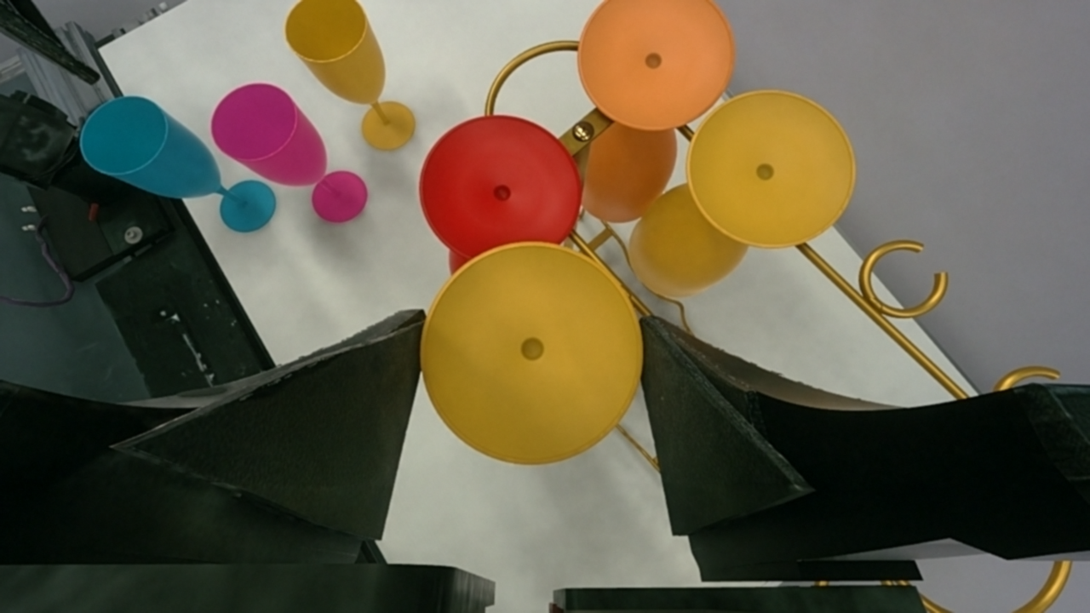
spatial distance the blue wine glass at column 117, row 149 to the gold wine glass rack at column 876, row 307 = 65 centimeters.
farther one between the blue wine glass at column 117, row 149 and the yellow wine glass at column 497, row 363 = The blue wine glass.
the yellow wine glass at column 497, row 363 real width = 8 centimeters.
